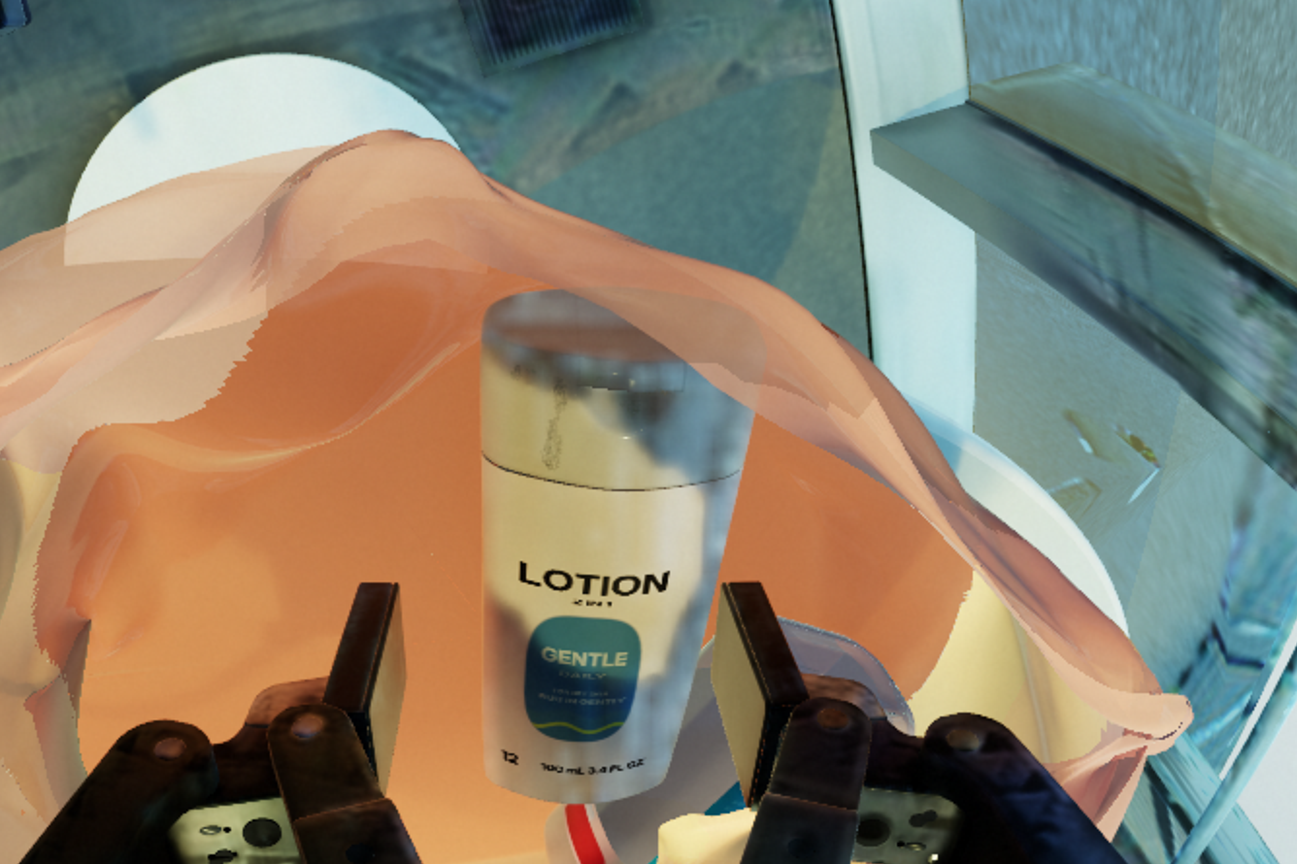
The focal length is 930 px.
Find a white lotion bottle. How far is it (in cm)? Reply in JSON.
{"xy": [637, 595], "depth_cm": 16.6}
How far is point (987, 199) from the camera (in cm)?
104.5
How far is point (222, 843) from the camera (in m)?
0.12
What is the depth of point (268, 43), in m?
1.04
